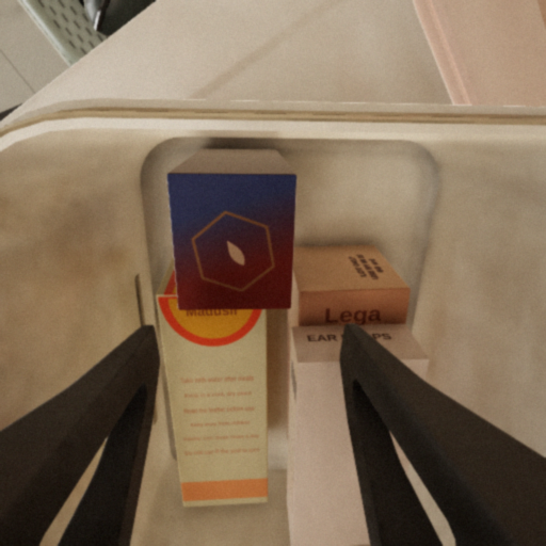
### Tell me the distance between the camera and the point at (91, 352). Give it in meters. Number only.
0.151

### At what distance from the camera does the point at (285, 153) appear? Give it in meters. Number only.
0.197

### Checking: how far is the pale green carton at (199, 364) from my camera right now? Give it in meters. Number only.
0.183

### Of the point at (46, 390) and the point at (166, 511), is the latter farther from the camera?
yep

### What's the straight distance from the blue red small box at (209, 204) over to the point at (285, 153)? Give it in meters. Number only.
0.092

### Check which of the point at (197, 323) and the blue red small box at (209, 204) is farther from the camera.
point at (197, 323)

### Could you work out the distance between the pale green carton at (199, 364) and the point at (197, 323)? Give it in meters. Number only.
0.021

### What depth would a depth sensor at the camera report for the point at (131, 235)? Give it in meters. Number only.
0.186

